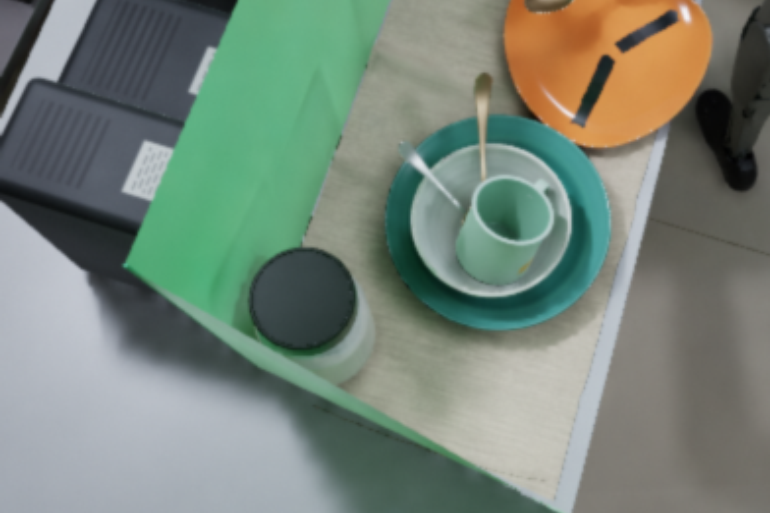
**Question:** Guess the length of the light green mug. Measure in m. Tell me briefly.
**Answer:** That's around 0.12 m.

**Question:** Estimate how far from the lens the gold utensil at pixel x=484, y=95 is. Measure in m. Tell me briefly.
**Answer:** Somewhere near 1.20 m.

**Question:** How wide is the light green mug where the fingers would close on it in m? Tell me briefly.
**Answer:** Best guess: 0.08 m.

